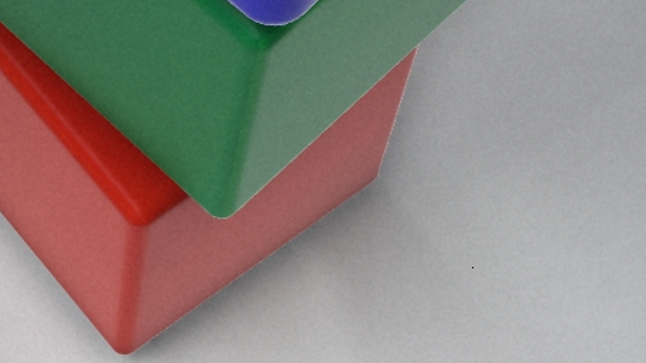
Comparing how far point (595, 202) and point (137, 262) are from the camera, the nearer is point (137, 262).
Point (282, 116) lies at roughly 29.0 centimetres from the camera.
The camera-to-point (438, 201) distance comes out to 36.9 centimetres.
